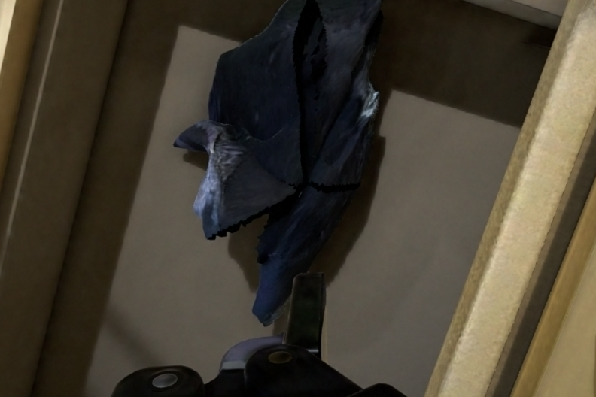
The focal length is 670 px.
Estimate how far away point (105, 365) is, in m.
0.41
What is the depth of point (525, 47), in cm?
38.3
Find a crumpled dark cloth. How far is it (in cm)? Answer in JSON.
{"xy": [299, 74], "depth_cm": 31.9}
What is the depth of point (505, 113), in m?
0.39
